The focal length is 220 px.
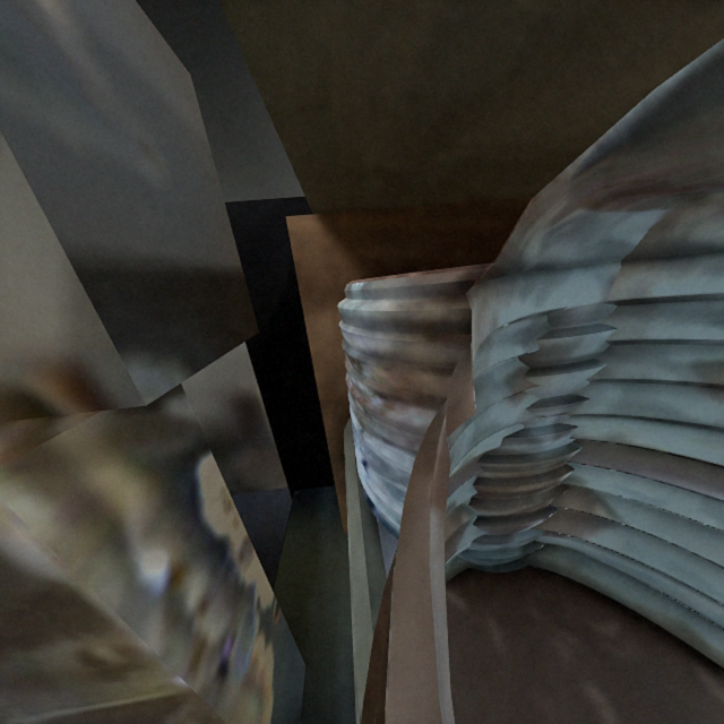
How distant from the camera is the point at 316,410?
34.0cm

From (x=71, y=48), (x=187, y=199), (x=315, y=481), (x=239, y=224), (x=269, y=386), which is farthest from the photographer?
(x=315, y=481)

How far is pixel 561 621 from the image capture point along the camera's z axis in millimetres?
74

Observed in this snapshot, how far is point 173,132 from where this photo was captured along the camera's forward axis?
0.095m

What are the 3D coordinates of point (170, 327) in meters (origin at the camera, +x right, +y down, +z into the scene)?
(-0.072, -0.013, 0.081)

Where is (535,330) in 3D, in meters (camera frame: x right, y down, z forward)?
(0.041, -0.007, 0.050)

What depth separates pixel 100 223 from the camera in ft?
0.200

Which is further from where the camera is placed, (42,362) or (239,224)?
(239,224)

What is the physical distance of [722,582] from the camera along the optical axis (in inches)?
2.42

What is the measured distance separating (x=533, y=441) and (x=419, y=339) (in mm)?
45

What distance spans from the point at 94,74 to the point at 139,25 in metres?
0.048

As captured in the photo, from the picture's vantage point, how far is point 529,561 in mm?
88

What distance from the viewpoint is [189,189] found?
0.101m

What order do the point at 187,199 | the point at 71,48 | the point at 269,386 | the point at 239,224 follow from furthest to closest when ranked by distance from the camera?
1. the point at 269,386
2. the point at 239,224
3. the point at 187,199
4. the point at 71,48

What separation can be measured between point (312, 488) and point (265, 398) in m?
0.200

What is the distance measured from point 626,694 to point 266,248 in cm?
35.4

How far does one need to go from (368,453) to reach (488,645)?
0.225 ft

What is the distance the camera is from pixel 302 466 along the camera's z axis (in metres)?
0.379

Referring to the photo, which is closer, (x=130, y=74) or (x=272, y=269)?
(x=130, y=74)

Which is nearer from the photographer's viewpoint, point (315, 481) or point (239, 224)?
point (239, 224)

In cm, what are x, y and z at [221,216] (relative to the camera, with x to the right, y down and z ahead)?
(-8.2, -8.5, 12.6)

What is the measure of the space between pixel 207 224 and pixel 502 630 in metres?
0.209

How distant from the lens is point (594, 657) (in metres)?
0.067
